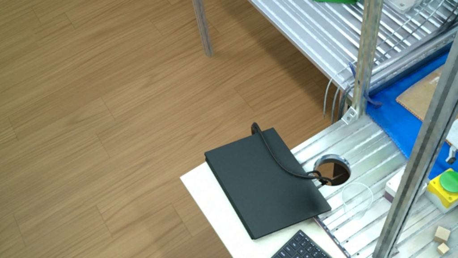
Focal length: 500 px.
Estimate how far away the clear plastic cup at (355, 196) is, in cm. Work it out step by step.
Actual size: about 9.3 cm
Opposite edges: (345, 214), (364, 184)
Size in the image = sqrt((364 - 345)^2 + (214 - 184)^2) = 36 px
Distance from the camera = focal length * actual size / size in the image = 500 * 9.3 / 36 = 129.2 cm
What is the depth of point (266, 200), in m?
1.307
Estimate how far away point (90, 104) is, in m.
2.611
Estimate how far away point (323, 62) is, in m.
1.531
